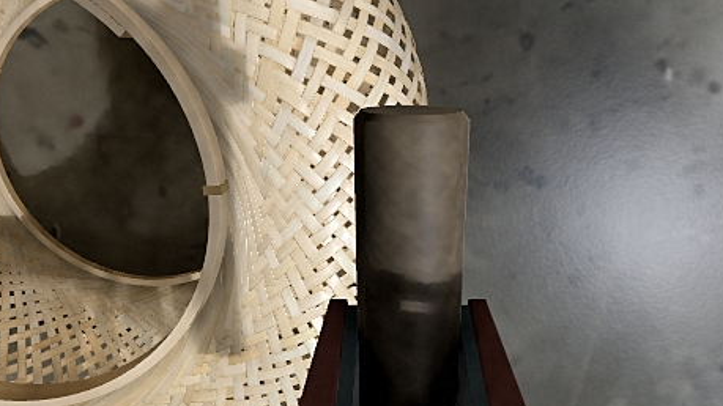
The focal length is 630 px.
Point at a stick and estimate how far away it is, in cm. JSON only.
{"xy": [404, 195], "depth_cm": 12.1}
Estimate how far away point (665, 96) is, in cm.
52.3
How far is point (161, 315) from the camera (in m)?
0.518
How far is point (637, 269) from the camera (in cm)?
56.8
